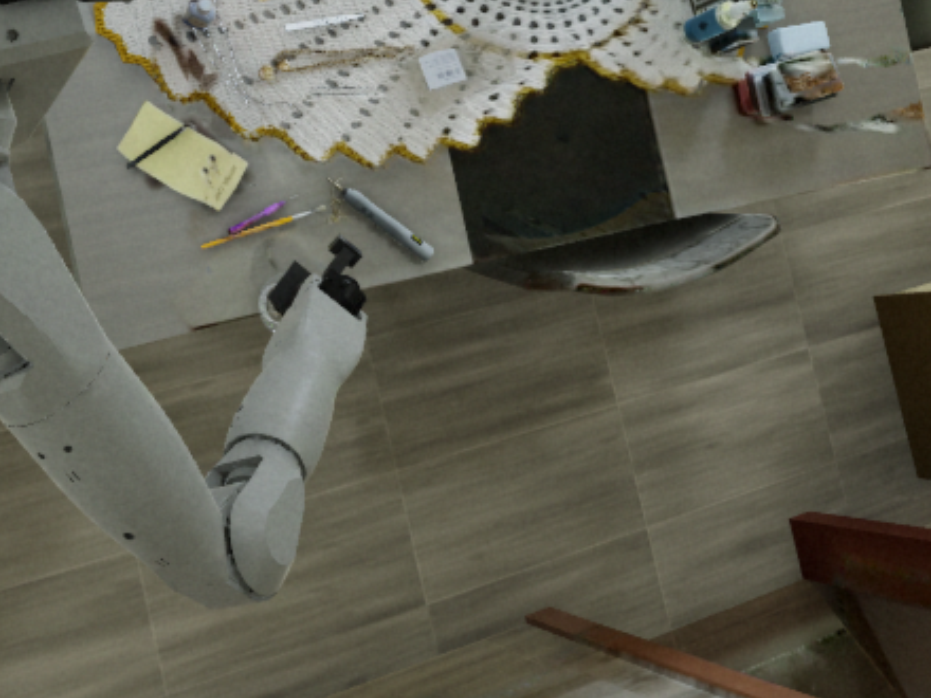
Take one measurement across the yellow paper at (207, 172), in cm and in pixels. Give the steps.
True size ≈ 12.7 cm
Endpoints: (162, 148), (236, 188)
Apparent size = √((236 − 162)² + (188 − 148)²) = 84 px
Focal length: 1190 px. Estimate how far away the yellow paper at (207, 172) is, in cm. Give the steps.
Distance from the camera = focal length × true size / apparent size = 1190 × 12.7 / 84 = 179.9 cm
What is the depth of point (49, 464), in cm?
102.2
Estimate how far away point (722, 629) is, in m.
2.987
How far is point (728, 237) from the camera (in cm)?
209.6
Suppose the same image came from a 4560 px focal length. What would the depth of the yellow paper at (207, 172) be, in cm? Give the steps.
Distance from the camera = focal length × true size / apparent size = 4560 × 12.7 / 84 = 689.4 cm
